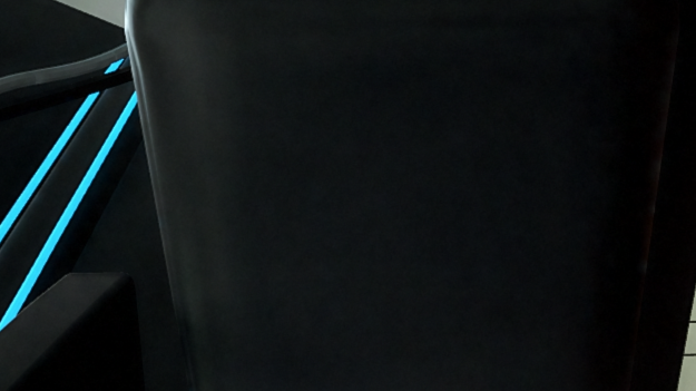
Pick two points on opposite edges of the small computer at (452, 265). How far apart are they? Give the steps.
Actual size ≈ 4.7 cm
Opposite edges: (166, 265), (647, 265)
Size in pixels = 647 − 166 = 481 px
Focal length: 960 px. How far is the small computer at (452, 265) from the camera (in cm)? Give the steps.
Depth = focal length × actual size / size in pixels = 960 × 4.7 / 481 = 9.4 cm
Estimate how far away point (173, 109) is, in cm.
8.3
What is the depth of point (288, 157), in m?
0.085
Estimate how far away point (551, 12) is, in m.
0.079
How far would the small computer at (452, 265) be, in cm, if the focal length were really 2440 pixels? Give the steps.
Depth = focal length × actual size / size in pixels = 2440 × 4.7 / 481 = 23.8 cm
